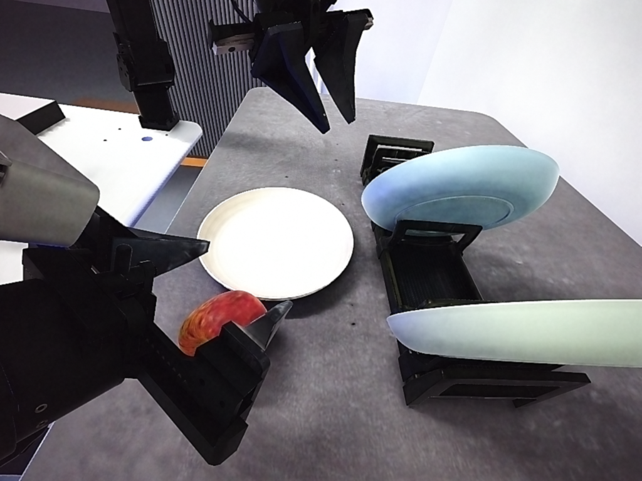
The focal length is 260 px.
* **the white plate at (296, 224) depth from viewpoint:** 38.8 cm
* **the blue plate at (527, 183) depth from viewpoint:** 22.4 cm
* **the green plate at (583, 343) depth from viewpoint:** 11.6 cm
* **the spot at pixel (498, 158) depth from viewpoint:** 21.2 cm
